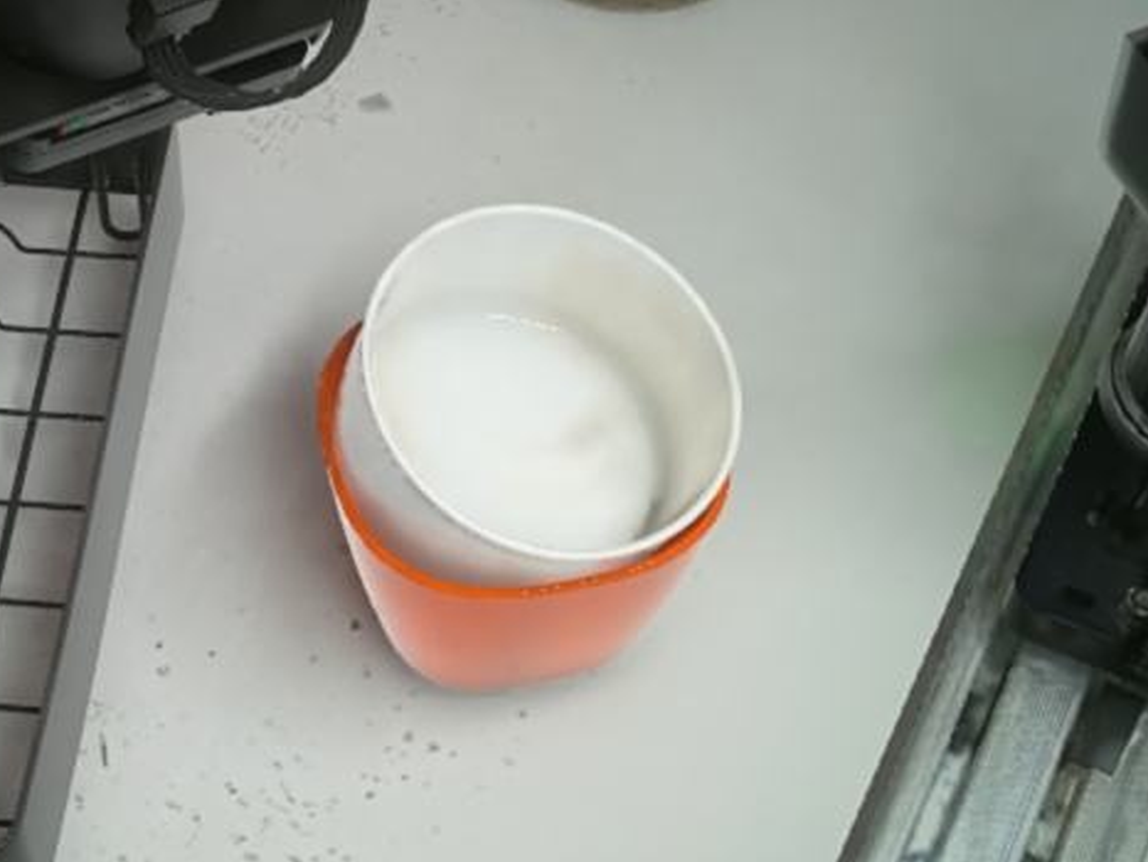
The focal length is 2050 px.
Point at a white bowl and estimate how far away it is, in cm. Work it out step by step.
Location: (562, 397)
Edges: (335, 396), (740, 396)
Size in pixels = 740 - 335 = 405 px
True size ≈ 11.1 cm
Depth = focal length × true size / size in pixels = 2050 × 11.1 / 405 = 56.2 cm
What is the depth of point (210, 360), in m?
0.692
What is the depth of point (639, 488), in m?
0.595
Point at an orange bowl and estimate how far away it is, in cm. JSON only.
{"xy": [602, 614], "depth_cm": 56.5}
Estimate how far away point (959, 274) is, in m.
0.706
